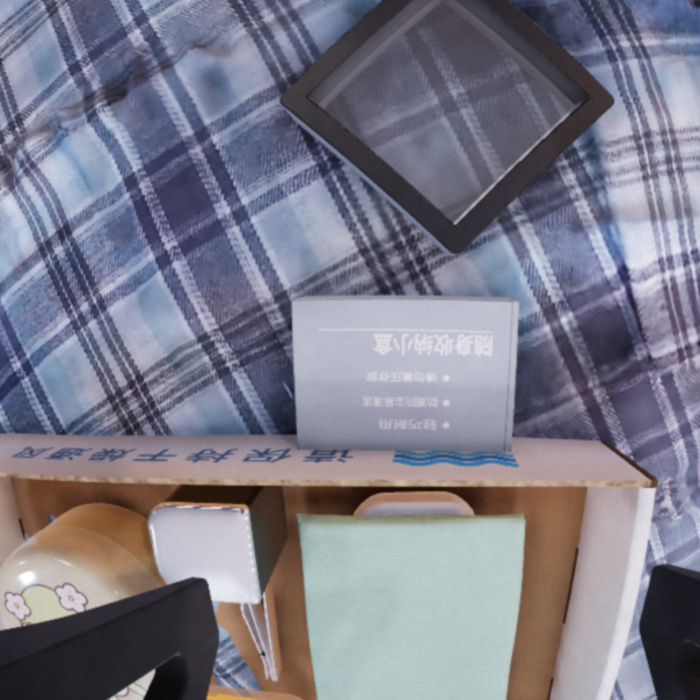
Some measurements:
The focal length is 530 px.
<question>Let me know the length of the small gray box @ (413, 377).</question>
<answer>6 centimeters</answer>
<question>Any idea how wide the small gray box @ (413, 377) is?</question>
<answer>5 centimeters</answer>
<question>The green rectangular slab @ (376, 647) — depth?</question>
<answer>17 centimeters</answer>
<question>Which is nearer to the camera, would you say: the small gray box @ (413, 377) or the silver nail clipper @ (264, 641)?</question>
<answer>the small gray box</answer>
